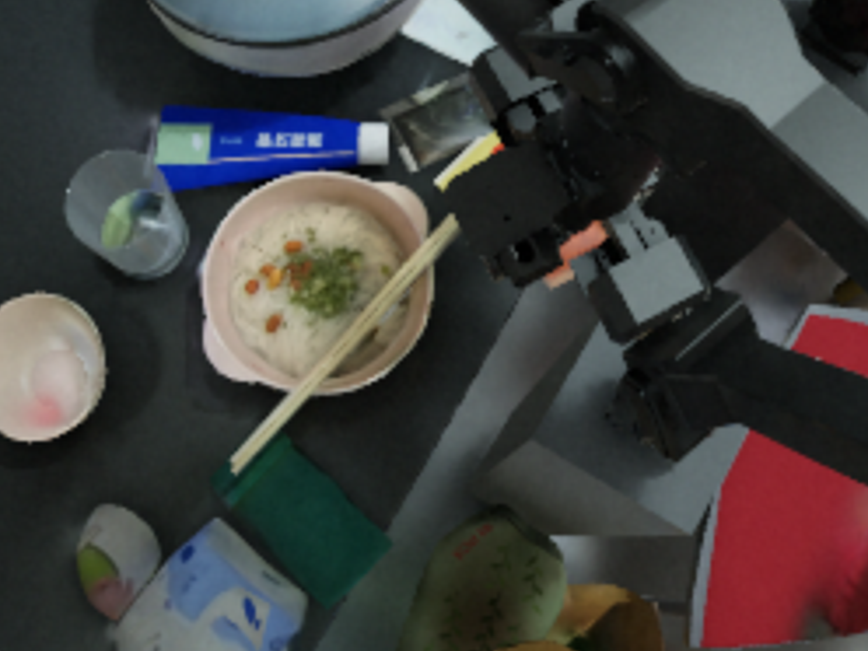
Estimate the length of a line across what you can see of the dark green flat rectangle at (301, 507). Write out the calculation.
Real span: about 7.0 cm
Edges: (262, 547), (332, 478)
Apparent span = sqrt((332 - 262)^2 + (547 - 478)^2) = 98 px
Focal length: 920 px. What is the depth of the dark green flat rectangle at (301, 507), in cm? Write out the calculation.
Depth = focal length * real span / apparent span = 920 * 7.0 / 98 = 65.7 cm
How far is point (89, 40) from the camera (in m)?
0.753
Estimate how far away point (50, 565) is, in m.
0.630
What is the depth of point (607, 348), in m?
0.669
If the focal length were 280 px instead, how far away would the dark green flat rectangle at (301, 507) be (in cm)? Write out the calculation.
Depth = focal length * real span / apparent span = 280 * 7.0 / 98 = 20.0 cm
